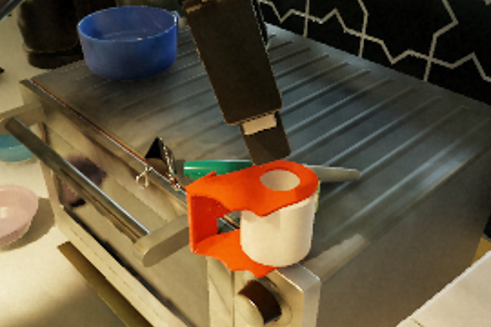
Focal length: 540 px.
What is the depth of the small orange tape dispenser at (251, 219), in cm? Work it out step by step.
Physical size ≈ 8.1 cm
Endpoints: (189, 224), (314, 215)
Apparent size = √((314 - 189)² + (224 - 215)²) = 125 px
Depth = focal length · physical size / apparent size = 540 · 8.1 / 125 = 35.0 cm
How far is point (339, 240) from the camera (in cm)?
37.8
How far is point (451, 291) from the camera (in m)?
0.273
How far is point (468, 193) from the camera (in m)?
0.491
